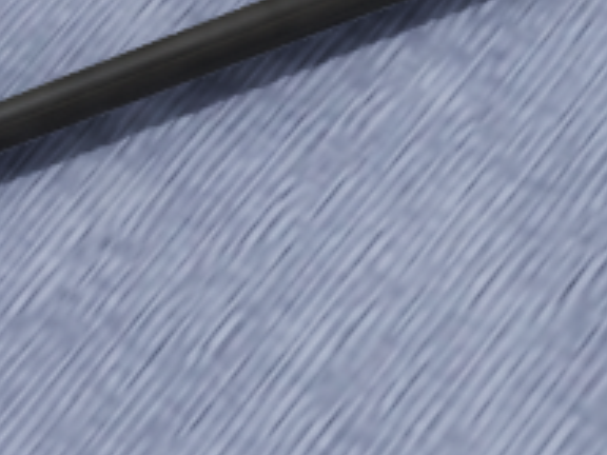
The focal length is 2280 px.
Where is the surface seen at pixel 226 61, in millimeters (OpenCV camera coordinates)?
(-7, -15, 208)

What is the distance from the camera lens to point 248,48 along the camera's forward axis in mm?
207

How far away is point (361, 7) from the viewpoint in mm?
207

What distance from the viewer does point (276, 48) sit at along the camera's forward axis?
0.21 m

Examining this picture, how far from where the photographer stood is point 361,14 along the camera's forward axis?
207 mm

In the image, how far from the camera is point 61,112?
208 mm

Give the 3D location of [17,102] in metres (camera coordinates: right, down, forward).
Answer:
(-0.026, -0.011, 0.208)

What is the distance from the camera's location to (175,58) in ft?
0.68

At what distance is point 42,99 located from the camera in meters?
0.21

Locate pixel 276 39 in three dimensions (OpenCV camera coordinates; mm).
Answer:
(-2, -17, 207)

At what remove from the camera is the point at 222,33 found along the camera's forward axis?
0.678ft

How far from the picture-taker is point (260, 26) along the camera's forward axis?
0.21 meters
